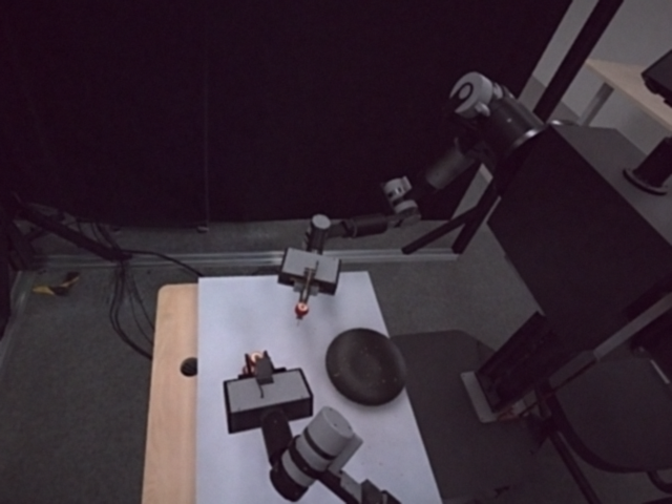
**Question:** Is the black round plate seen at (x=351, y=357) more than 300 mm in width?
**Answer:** no

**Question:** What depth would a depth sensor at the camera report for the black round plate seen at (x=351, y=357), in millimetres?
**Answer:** around 1029 mm

